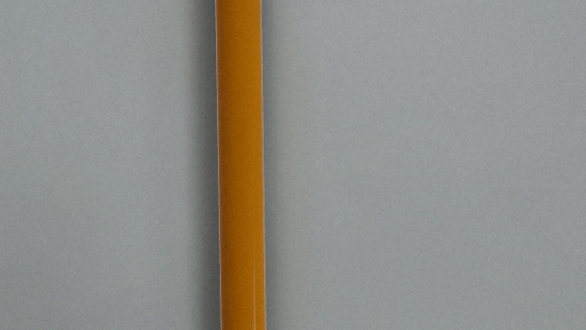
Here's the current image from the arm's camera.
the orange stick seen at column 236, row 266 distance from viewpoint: 10.8 cm
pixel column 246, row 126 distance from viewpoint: 10.8 cm
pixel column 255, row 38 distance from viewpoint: 10.8 cm
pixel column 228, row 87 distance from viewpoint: 10.8 cm
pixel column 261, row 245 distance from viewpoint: 10.9 cm
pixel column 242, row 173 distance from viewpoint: 10.8 cm
